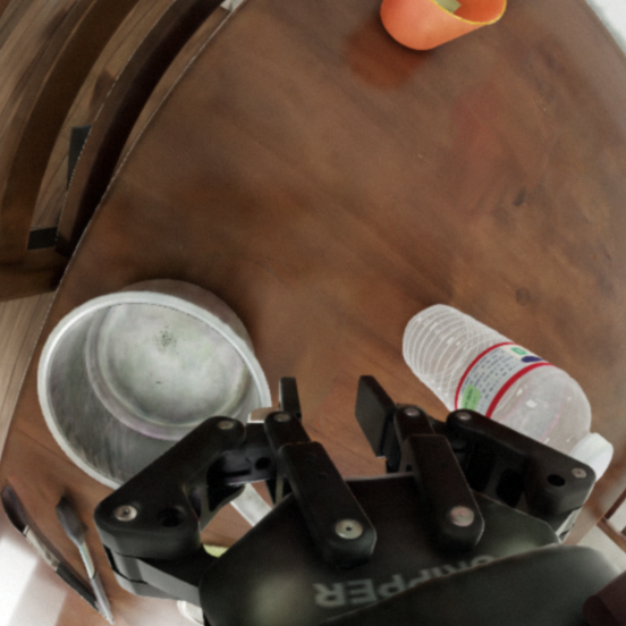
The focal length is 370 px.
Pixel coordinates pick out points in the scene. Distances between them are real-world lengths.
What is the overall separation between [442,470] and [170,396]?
0.824 feet

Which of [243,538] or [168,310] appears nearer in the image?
[243,538]

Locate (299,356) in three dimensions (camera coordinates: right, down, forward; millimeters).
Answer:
(-10, 35, 297)

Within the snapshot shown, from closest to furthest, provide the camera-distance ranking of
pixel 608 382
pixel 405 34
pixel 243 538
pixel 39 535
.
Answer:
1. pixel 243 538
2. pixel 405 34
3. pixel 39 535
4. pixel 608 382

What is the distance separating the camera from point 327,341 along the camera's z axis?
0.297 meters

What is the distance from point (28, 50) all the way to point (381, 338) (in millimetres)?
1309

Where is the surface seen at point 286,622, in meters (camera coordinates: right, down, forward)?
(-0.003, 0.053, 0.048)

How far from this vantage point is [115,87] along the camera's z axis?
23.9cm

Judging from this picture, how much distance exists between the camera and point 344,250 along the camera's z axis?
27.8 cm

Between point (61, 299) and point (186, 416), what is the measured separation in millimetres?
144

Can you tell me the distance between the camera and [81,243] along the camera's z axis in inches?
9.44

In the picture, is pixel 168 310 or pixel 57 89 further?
pixel 168 310

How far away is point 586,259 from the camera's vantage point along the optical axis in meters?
0.327

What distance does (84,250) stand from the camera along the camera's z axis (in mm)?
242

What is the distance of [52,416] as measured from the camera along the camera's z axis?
7.66 inches

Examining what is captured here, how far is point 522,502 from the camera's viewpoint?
8.9 centimetres

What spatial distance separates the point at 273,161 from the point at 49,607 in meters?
0.745
